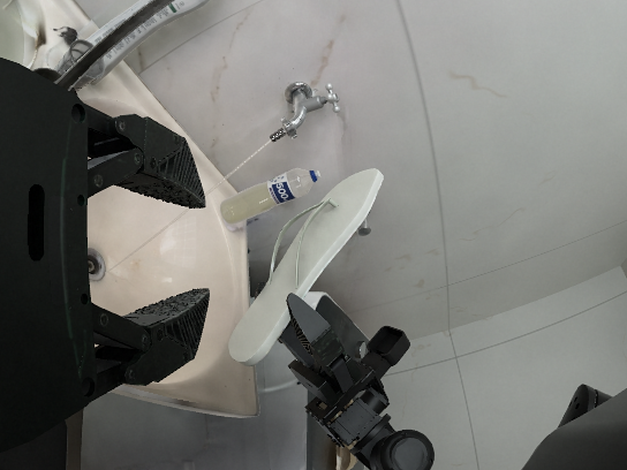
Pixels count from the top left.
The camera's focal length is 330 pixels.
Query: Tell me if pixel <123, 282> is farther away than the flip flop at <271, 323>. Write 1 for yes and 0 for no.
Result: 1
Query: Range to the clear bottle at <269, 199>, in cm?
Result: 65.8cm.
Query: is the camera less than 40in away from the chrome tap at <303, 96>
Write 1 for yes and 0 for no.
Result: 1
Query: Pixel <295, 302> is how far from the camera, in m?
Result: 0.316m.
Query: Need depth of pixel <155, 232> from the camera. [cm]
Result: 63.3cm.
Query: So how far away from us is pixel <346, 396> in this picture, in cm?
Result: 38.1cm.
